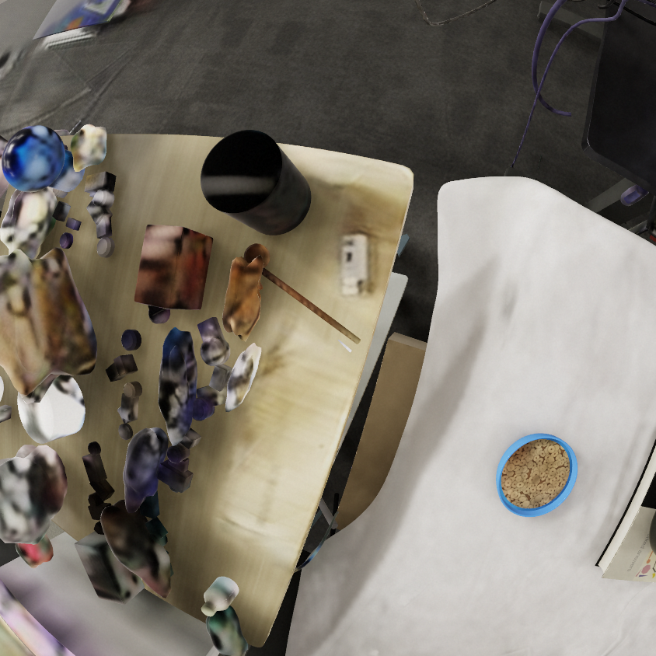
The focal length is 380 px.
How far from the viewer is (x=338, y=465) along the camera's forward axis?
3.903 feet

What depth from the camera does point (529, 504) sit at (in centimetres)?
37.0

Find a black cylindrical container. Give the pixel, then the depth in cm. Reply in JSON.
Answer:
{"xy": [276, 204], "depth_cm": 31.0}

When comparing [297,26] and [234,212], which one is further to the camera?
[297,26]

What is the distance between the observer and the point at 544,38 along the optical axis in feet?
3.227

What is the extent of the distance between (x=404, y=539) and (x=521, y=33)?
1.605 m

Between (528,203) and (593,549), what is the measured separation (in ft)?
1.538

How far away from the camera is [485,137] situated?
1.062m

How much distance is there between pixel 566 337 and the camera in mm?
385

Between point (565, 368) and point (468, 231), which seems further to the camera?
point (468, 231)

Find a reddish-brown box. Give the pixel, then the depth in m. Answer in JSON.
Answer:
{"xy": [183, 271], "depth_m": 0.359}

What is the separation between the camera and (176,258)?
345 millimetres

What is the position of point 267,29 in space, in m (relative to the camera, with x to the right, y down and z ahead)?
(-0.219, -1.201, 1.203)

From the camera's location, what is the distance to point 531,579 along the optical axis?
397 millimetres

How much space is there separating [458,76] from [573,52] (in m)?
0.511

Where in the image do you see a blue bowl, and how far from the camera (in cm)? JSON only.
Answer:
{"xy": [528, 492], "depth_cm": 37.1}

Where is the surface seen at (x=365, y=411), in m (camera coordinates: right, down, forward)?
(0.118, 0.259, 1.168)

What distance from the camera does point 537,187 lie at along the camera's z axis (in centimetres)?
40.8

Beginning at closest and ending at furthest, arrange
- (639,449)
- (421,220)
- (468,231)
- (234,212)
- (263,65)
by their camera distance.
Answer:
(234,212)
(639,449)
(468,231)
(421,220)
(263,65)

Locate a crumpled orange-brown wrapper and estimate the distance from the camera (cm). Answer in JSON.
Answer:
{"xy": [235, 304], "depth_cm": 36.9}

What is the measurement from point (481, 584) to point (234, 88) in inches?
63.35
